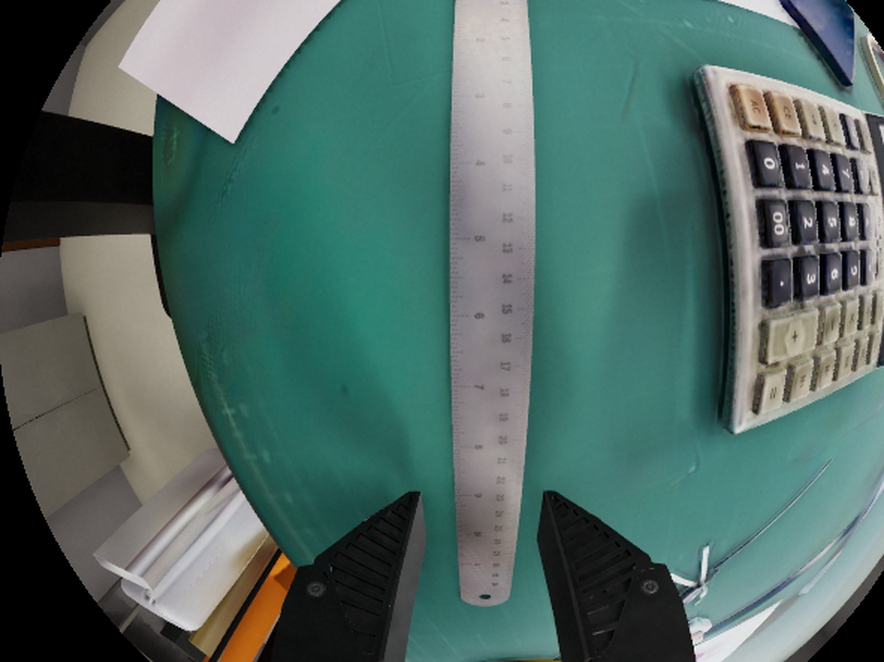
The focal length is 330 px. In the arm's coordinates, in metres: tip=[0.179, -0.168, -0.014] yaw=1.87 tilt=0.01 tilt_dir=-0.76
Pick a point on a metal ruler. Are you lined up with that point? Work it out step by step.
Metal ruler: at (488, 2)
Going straight down, the gripper lands at: (482, 490)
Gap right in the image ≈ 0.002 m
Gap up in the image ≈ 0.195 m
Image right, in the arm's axes = (cos(yaw), sin(yaw)) = (cos(1.87), sin(1.87)) = (-0.295, 0.956)
Image up, in the arm's axes = (-sin(yaw), cos(yaw)) = (-0.956, -0.295)
Move = gap right * image right + gap up * image up = 0.002 * (-0.295, 0.956) + 0.195 * (-0.956, -0.295) = (-0.187, -0.056) m
New position = tip + move = (0.179, -0.168) + (-0.187, -0.056) = (-0.008, -0.224) m
Length of the move = sqrt((-0.187)^2 + (-0.056)^2) = 0.195 m
Lined up (within 0.02 m)? 0.195 >= 0.02, so no
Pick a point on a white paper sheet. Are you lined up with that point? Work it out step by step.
White paper sheet: at (220, 44)
Going straight down, the gripper lands at: (482, 490)
Gap right in the image ≈ -0.127 m
Gap up in the image ≈ 0.206 m
Image right, in the arm's axes = (cos(yaw), sin(yaw)) = (cos(1.87), sin(1.87)) = (-0.295, 0.956)
Image up, in the arm's axes = (-sin(yaw), cos(yaw)) = (-0.956, -0.295)
Move = gap right * image right + gap up * image up = -0.127 * (-0.295, 0.956) + 0.206 * (-0.956, -0.295) = (-0.159, -0.182) m
New position = tip + move = (0.179, -0.168) + (-0.159, -0.182) = (0.020, -0.350) m
Length of the move = sqrt((-0.159)^2 + (-0.182)^2) = 0.242 m
Lined up (within 0.02 m)? 0.242 >= 0.02, so no
